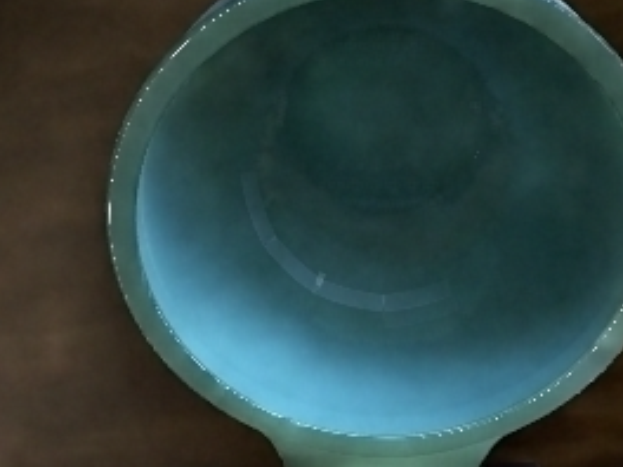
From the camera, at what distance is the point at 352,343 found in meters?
0.184

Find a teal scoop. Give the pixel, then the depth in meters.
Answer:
(303, 262), 0.187 meters

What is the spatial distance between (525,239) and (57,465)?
78 mm

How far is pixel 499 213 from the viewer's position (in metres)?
0.185

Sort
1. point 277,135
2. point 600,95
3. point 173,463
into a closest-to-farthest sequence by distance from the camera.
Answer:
1. point 600,95
2. point 277,135
3. point 173,463

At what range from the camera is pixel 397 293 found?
188 mm

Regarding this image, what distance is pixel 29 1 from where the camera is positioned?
0.183 m

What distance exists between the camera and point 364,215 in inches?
7.45

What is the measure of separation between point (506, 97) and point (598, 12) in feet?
0.056

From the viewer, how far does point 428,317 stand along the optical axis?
0.608ft

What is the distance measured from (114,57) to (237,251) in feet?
0.099

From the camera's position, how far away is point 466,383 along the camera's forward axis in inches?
6.94

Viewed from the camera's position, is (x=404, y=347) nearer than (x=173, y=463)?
Yes

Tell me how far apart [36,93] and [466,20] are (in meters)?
0.058

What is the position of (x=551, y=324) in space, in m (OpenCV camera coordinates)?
(0.030, 0.011, 0.174)

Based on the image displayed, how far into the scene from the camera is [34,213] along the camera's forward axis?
0.193 metres

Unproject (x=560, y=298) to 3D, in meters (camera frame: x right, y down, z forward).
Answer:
(0.031, 0.008, 0.175)
